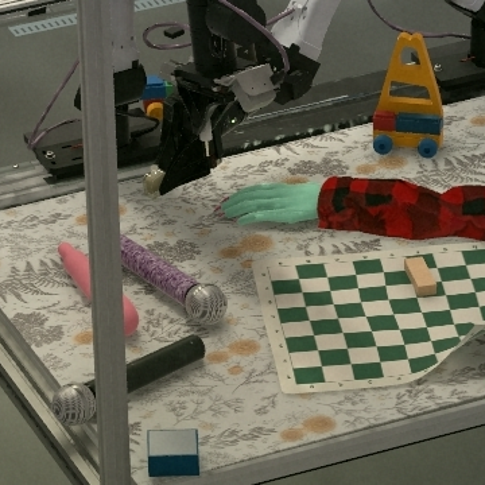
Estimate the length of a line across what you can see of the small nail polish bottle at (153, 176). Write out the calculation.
Real size ≈ 4.6 cm
Endpoints: (150, 197), (156, 164)
Size in pixels = sqrt((156 - 150)^2 + (197 - 164)^2) = 34 px
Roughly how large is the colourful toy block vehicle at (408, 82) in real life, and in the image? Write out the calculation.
Real size ≈ 16.5 cm
Endpoints: (408, 34), (408, 146)
Size in pixels = 146 - 34 = 112 px
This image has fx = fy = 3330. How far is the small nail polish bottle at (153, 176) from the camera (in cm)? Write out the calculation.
Depth = focal length * real size / size in pixels = 3330 * 4.6 / 34 = 450.5 cm
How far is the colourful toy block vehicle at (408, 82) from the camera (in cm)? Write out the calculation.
Depth = focal length * real size / size in pixels = 3330 * 16.5 / 112 = 490.6 cm
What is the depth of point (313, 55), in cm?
459.7
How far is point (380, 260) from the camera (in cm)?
444.2
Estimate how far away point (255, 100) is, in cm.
425.3
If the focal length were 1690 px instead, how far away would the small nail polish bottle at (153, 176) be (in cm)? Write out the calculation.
Depth = focal length * real size / size in pixels = 1690 * 4.6 / 34 = 228.6 cm
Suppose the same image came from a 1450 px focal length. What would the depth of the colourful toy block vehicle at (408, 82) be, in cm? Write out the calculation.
Depth = focal length * real size / size in pixels = 1450 * 16.5 / 112 = 213.6 cm
